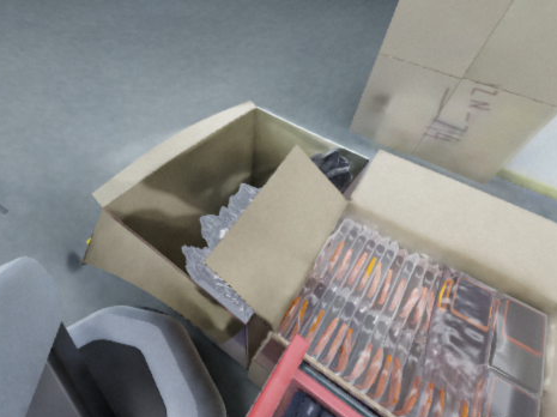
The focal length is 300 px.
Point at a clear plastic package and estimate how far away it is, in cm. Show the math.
Pixel: (471, 327)
Edge pixels: (454, 398), (465, 274)
Span in pixels = √((465 − 454)² + (398 − 274)²) = 124 px
Real span ≈ 21.7 cm
Distance = focal length × real span ÷ span in pixels = 300 × 21.7 ÷ 124 = 52.5 cm
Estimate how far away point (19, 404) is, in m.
0.304
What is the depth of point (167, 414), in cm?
62.8
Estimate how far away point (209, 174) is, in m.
0.889
